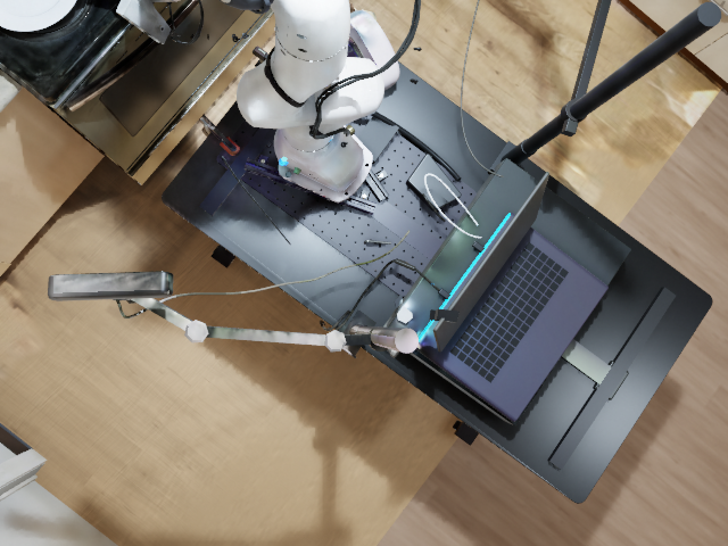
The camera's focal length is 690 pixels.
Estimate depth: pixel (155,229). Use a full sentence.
The range from the camera to pixel (155,229) is 2.31 m.
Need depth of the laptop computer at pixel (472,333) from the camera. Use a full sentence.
The estimated depth of the laptop computer at pixel (472,333) from the camera is 1.49 m.
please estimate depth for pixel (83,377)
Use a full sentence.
In this image, the depth of pixel (83,377) is roughly 2.25 m.
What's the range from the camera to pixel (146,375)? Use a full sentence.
The camera sees pixel (146,375) at a depth of 2.27 m.
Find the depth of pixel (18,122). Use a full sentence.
From the viewpoint of this photo, pixel (18,122) is 1.61 m away.
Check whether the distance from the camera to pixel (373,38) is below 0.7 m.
No.
